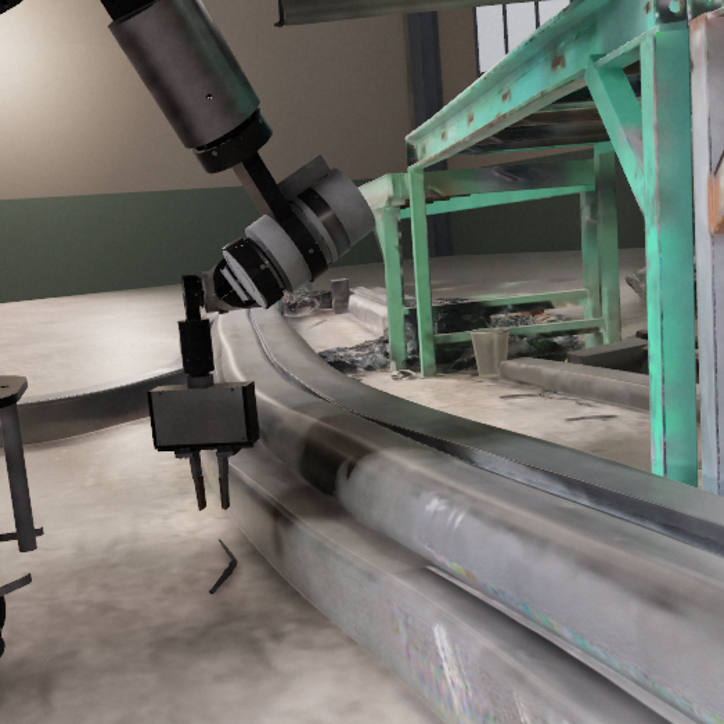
<question>The long grey strip at x=586, y=384 — depth?</question>
<answer>2.37 m</answer>
<question>The green metal rack at x=584, y=64 — depth?</question>
<answer>1.36 m</answer>
<question>The point at x=505, y=362 — depth?</question>
<answer>2.73 m</answer>
